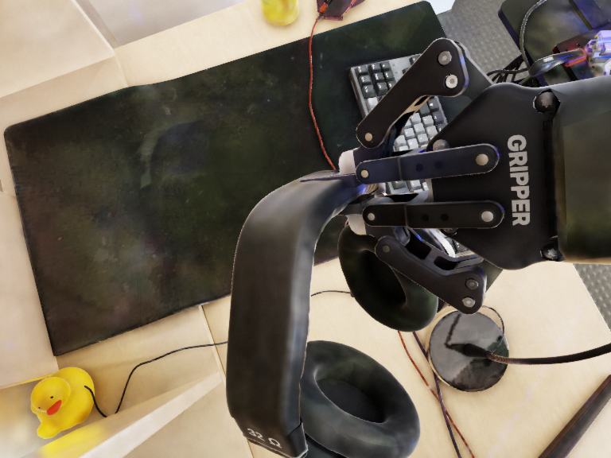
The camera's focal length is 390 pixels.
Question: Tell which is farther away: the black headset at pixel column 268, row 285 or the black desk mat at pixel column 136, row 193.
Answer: The black desk mat.

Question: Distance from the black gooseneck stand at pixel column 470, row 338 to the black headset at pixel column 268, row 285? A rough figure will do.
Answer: 51cm.

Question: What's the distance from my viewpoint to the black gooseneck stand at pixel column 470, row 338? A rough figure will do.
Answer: 59cm.

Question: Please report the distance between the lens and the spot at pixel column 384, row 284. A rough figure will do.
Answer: 35cm.

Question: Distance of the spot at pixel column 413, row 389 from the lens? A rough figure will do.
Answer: 60cm.

